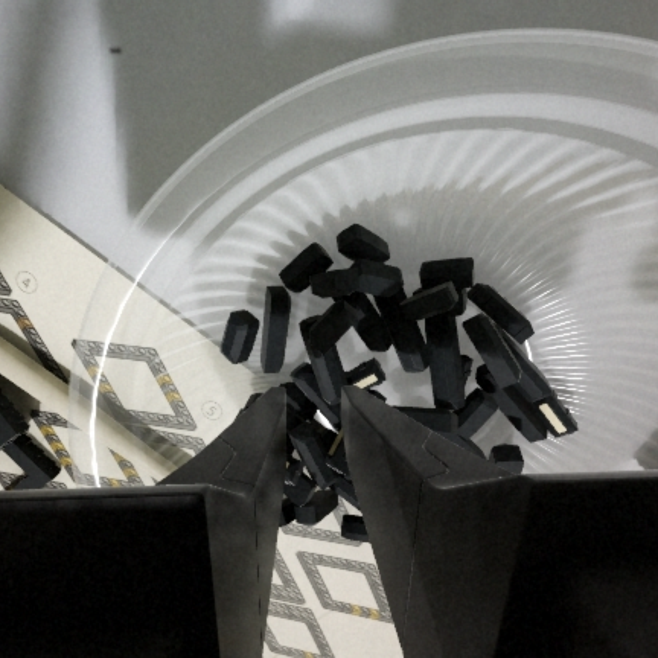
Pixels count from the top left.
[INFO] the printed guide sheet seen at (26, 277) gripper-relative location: 0.10 metres left, 0.03 metres up, 0.05 metres forward
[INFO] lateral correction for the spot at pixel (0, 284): 0.11 metres left
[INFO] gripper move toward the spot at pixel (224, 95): 0.02 metres left, 0.08 metres up, 0.04 metres forward
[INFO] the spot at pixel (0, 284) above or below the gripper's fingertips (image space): Above
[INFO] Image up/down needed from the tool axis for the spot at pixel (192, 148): Up
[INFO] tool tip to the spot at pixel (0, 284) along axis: 0.05 metres
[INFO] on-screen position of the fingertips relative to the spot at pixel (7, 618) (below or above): Above
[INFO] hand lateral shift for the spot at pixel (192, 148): 0.04 metres left
